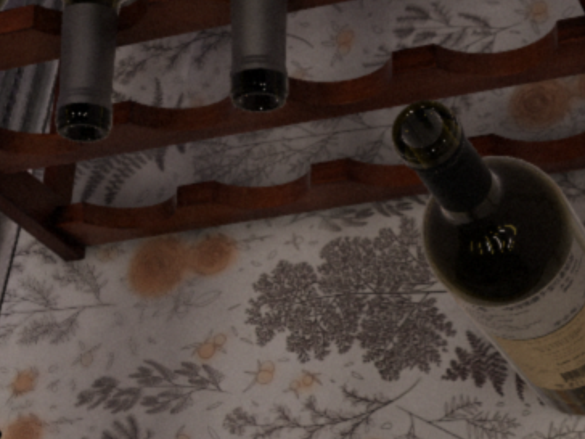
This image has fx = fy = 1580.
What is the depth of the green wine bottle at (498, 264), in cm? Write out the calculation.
True span ≈ 7.2 cm
Opposite edges: (451, 296), (575, 213)
Span in the image = √((575 - 451)² + (296 - 213)²) = 149 px
Depth = focal length · true span / span in the image = 1580 · 7.2 / 149 = 76.3 cm
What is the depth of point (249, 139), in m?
1.091
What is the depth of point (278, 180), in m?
1.065
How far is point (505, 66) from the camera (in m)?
0.882
